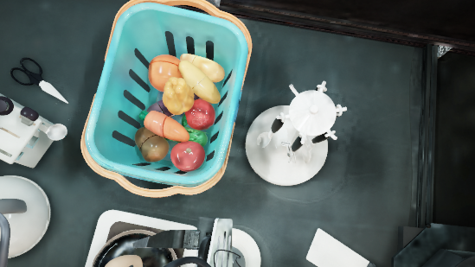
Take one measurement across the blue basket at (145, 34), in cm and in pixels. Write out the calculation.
Physical size ≈ 18.6 cm
Edge pixels: (100, 77), (236, 115)
Size in the image = √((236 - 100)² + (115 - 77)²) = 141 px
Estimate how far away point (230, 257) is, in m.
0.423
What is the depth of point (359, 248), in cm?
61.9
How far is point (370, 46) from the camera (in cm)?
68.8
